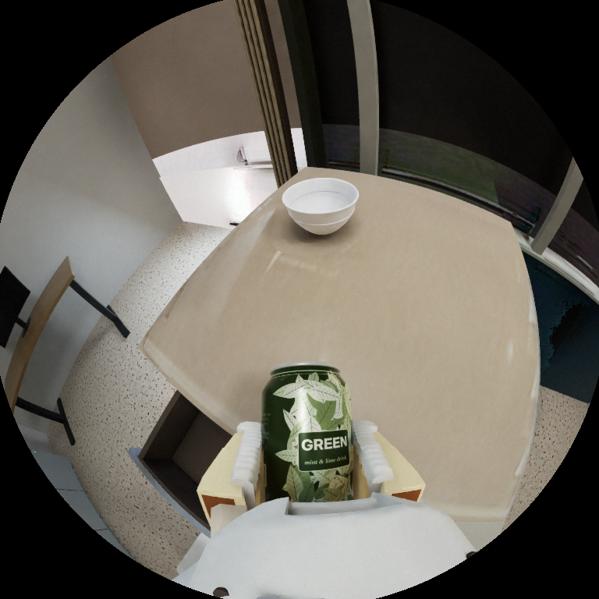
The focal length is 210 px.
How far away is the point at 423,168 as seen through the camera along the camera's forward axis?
1.600 ft

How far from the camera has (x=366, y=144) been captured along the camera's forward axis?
1.483 feet

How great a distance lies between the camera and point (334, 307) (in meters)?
0.27

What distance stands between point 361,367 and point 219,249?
31.3cm

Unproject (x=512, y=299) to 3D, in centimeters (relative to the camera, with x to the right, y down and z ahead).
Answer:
(34.5, -0.1, 22.3)

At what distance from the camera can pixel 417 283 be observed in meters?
0.27

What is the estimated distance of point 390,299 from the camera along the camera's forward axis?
261mm

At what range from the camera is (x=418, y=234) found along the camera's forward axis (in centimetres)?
32.2

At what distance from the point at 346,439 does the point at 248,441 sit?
60 millimetres

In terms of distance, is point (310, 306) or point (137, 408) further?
point (137, 408)

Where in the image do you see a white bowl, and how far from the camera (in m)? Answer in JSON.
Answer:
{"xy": [312, 201], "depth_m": 0.369}

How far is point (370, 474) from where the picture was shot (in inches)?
2.71

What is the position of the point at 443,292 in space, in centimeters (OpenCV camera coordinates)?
(20.3, -0.9, 25.3)

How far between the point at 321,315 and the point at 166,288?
1.76 meters

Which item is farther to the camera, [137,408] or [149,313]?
[149,313]

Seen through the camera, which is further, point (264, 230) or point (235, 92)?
point (235, 92)

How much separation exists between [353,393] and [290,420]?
0.12m

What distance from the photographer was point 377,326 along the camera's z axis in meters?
0.24
